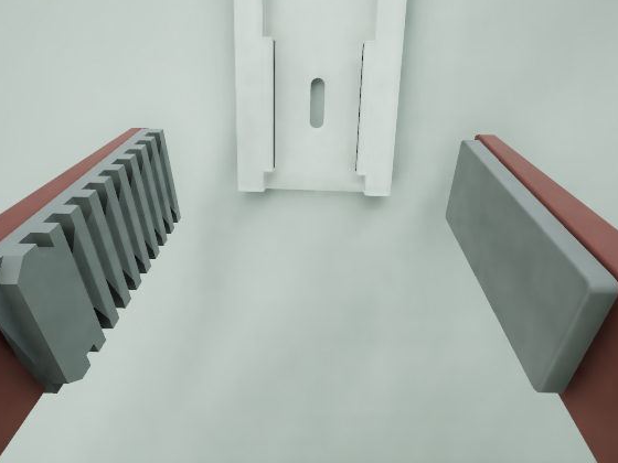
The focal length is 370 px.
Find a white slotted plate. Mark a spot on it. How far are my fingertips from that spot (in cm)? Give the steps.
Where the fingertips would meet: at (312, 177), depth ≈ 7.7 cm
White slotted plate: at (325, 36), depth ≈ 9.4 cm
Ahead = object depth − fingertip depth = 9.4 − 7.7 = 1.7 cm
Right of the fingertips ≈ 0.3 cm
Down from the fingertips ≈ -3.6 cm
Straight-line distance = √(ahead² + right² + down²) = √(1.7² + 0.3² + (-3.6)²) = 4.0 cm
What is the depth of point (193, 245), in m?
0.111
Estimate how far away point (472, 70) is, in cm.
9.8
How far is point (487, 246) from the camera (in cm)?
6.0
